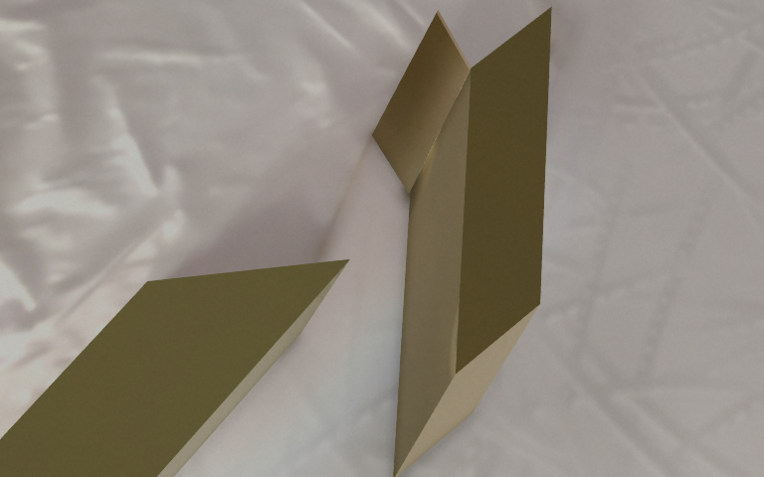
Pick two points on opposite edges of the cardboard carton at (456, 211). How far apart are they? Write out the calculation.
Real size ~ 30.3 cm
Edge pixels: (448, 434), (462, 53)
Size in pixels = sqrt((462 - 448)**2 + (434 - 53)**2) = 381 px
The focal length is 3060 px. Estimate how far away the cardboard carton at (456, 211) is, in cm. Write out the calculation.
Distance from the camera = focal length * real size / size in pixels = 3060 * 30.3 / 381 = 243.4 cm
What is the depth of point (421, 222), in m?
2.49
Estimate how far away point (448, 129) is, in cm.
243.6
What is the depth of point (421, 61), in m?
2.44
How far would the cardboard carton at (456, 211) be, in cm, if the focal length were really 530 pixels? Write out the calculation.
Distance from the camera = focal length * real size / size in pixels = 530 * 30.3 / 381 = 42.1 cm
